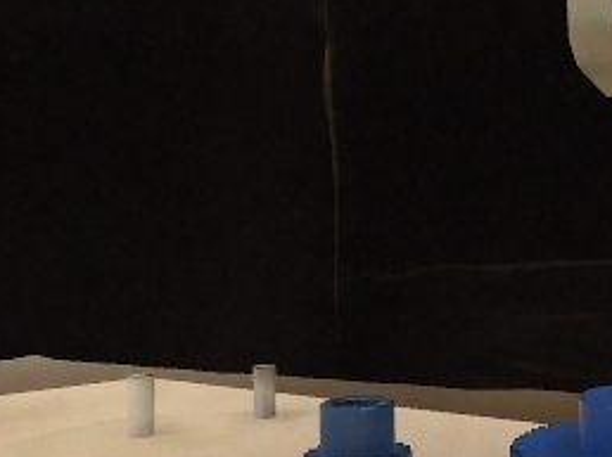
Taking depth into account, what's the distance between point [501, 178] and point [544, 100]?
106 millimetres
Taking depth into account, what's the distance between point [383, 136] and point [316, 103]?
107 millimetres
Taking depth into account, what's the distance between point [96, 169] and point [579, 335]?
635 millimetres
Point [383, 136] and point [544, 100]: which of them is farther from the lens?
point [383, 136]
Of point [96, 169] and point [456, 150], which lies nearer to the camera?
point [456, 150]
